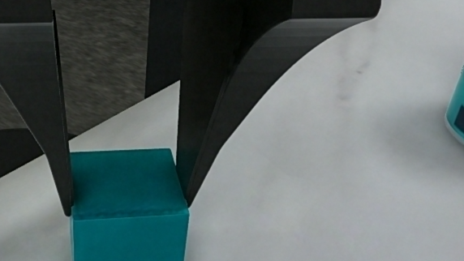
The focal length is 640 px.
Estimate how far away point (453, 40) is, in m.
0.453
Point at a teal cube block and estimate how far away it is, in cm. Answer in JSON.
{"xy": [126, 252], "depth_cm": 22.6}
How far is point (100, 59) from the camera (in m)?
1.925
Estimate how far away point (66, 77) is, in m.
1.825
